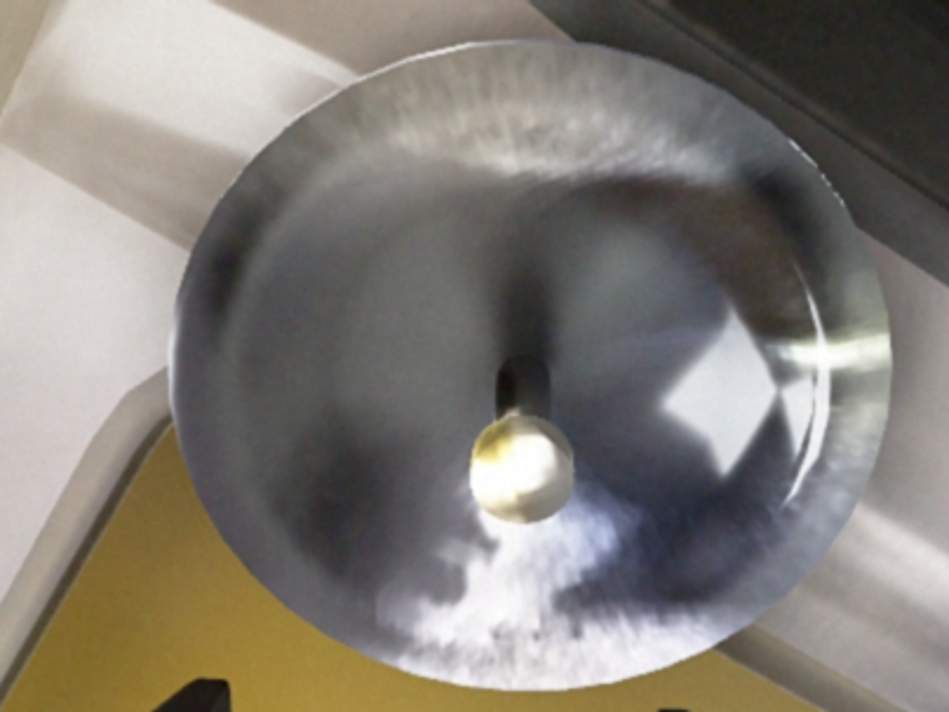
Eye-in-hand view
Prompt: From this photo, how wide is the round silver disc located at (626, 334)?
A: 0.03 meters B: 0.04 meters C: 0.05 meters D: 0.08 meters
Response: D

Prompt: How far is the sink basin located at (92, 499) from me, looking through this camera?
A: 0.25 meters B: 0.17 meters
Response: B

